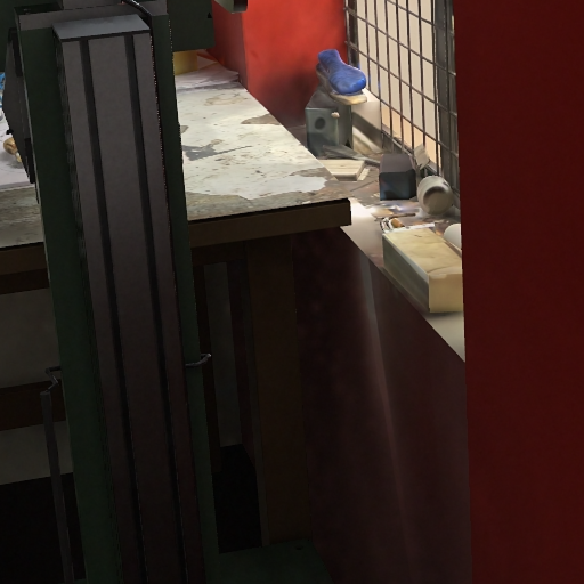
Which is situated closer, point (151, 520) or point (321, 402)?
point (151, 520)

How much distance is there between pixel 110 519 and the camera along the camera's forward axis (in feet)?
5.351

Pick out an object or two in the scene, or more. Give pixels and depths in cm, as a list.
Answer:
- off-white container (441, 200): 198.0 cm
- blue brush (334, 78): 224.7 cm
- pale yellow box (432, 260): 171.3 cm

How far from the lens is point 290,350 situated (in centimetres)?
205.0

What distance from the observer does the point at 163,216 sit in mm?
1452

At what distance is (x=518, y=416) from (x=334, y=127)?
0.920 metres

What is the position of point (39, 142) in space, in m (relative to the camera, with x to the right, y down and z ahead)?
(-0.239, -0.142, 1.482)

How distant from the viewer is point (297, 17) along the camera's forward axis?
2404 millimetres

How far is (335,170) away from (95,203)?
0.788 metres

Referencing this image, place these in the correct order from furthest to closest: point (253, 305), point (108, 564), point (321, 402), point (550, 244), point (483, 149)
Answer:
point (321, 402)
point (253, 305)
point (108, 564)
point (483, 149)
point (550, 244)

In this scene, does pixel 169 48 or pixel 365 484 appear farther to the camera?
pixel 365 484

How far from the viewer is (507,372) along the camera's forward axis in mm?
1439

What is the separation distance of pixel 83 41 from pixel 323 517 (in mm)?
1133

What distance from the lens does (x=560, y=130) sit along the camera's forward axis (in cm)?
122.8

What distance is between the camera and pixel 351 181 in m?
2.159

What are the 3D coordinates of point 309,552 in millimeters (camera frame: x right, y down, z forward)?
(24, 348, 2105)

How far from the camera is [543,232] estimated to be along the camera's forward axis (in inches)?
51.04

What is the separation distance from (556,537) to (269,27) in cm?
122.1
